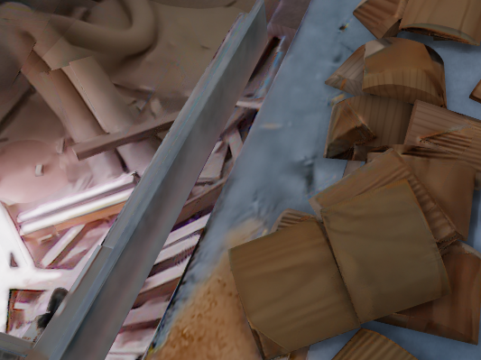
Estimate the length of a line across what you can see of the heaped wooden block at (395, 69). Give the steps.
Real size ~ 11.8 cm
Edges: (363, 65), (444, 76)
Size in pixels = sqrt((444 - 363)**2 + (76 - 65)**2) = 82 px
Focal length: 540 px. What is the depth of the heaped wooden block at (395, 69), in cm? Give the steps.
Depth = focal length * real size / size in pixels = 540 * 11.8 / 82 = 77.7 cm
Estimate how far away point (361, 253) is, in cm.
52.8
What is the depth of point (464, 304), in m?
0.55
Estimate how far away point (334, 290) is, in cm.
54.6
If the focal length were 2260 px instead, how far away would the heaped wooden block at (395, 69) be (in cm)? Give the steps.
Depth = focal length * real size / size in pixels = 2260 * 11.8 / 82 = 325.2 cm
